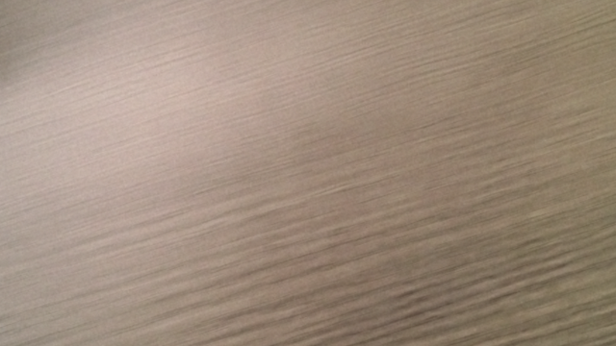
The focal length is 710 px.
From where this photo was taken, how far away is pixel [481, 264]?
188 millimetres

please estimate depth for pixel [18, 78]
177 millimetres

depth from camera for pixel [35, 39]
175 millimetres

What's the range from the camera to pixel [284, 15]?
175 millimetres

What's the camera's distance to pixel [573, 255]?
188 millimetres

how far away is pixel [481, 264] from pixel [218, 24]
92 millimetres

